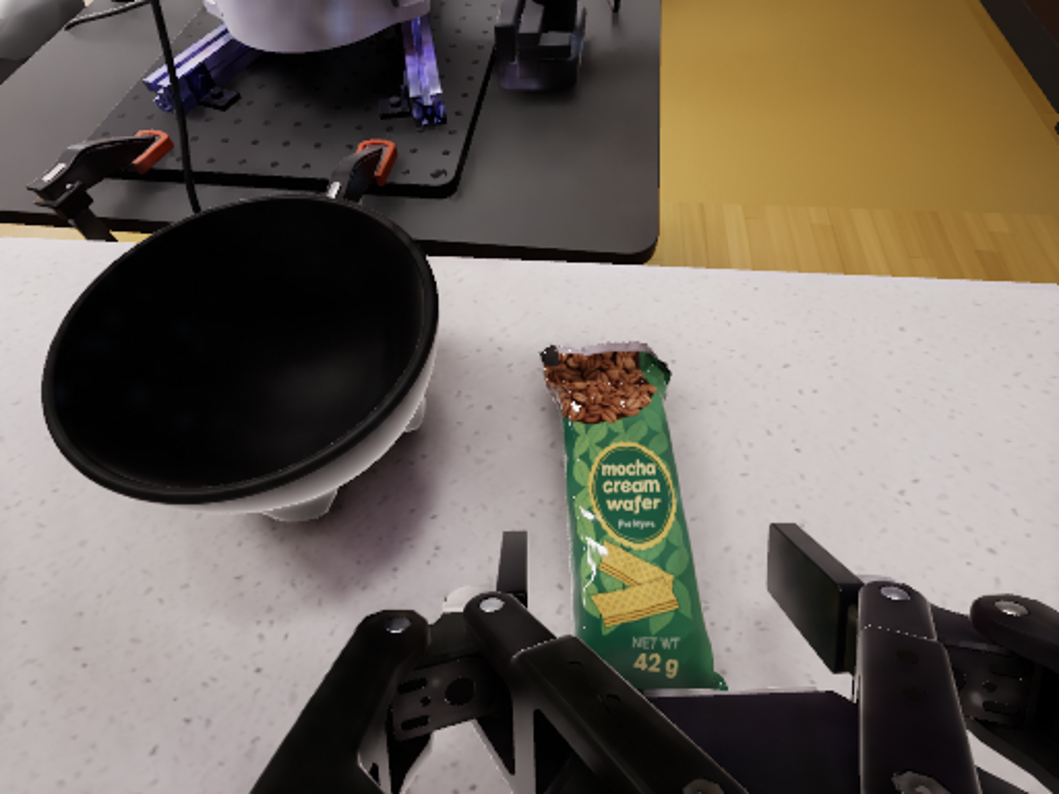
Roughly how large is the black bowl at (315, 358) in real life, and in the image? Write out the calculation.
Physical span ≈ 12.2 cm
Edge pixels: (56, 334), (431, 370)
Span in pixels = √((431 - 56)² + (370 - 334)²) = 377 px
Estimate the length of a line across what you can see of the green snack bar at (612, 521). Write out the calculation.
Physical span ≈ 3.9 cm
Edge pixels: (567, 530), (684, 509)
Span in pixels = √((684 - 567)² + (530 - 509)²) = 119 px
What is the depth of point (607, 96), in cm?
47.7
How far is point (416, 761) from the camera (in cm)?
10.3
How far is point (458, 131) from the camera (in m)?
0.436
